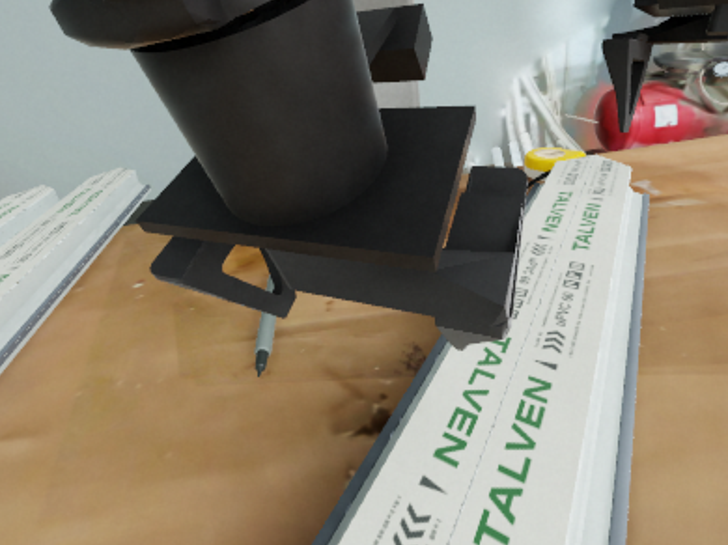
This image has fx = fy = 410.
The range from the camera to the point at 98,226 is 56 cm.
The estimated depth of the point at 394,60 from the camera is 17 cm.
The straight-line distance between the point at 98,226 and the point at 665,0 is 65 cm.
